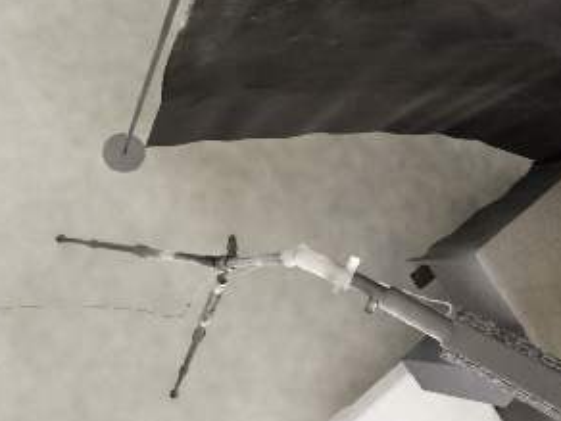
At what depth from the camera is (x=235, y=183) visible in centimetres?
254.9

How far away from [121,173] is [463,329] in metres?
1.619

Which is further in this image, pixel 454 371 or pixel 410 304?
pixel 454 371

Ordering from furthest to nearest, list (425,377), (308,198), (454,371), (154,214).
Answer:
(308,198), (154,214), (425,377), (454,371)

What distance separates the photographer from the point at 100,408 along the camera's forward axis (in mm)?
2332

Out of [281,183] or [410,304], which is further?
[281,183]

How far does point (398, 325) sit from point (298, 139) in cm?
83.7

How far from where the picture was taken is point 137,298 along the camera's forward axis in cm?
240.5

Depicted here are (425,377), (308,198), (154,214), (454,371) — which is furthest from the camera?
(308,198)

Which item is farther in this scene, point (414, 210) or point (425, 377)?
point (414, 210)

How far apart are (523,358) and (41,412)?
1.689 meters

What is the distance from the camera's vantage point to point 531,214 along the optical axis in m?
2.018

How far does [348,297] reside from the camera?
8.555ft

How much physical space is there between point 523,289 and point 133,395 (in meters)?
1.315

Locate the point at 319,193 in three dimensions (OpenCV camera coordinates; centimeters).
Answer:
(15.5, -6.7, 263.4)

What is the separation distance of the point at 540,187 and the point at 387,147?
0.773 metres

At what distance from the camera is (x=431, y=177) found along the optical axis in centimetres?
278.1

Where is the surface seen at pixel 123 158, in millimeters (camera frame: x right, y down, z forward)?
(-532, -184, 2444)

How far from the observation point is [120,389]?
7.724 ft

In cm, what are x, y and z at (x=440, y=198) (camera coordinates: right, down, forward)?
(67.8, -4.5, 277.9)

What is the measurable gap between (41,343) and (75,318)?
0.388ft

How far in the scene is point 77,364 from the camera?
233.2cm

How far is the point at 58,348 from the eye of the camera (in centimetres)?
232.4
